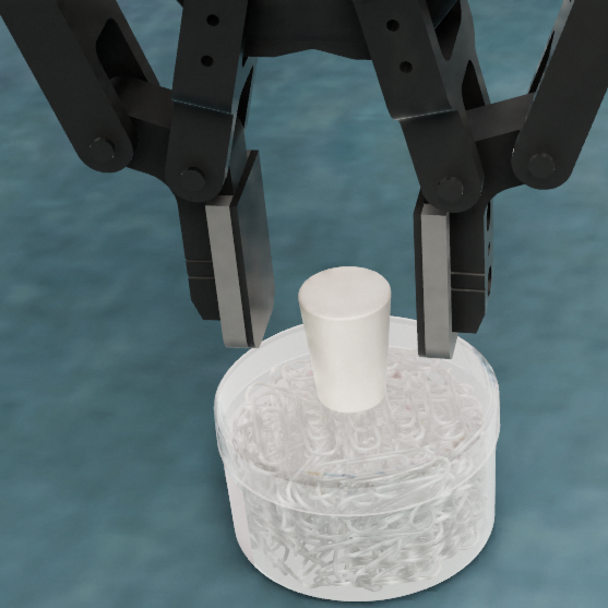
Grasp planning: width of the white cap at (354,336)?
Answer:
1.7 centimeters
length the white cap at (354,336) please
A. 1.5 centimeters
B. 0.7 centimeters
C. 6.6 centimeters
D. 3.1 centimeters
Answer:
D
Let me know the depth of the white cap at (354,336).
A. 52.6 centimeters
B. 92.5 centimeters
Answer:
A
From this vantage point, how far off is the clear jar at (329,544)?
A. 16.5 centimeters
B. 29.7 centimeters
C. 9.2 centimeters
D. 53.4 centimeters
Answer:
D
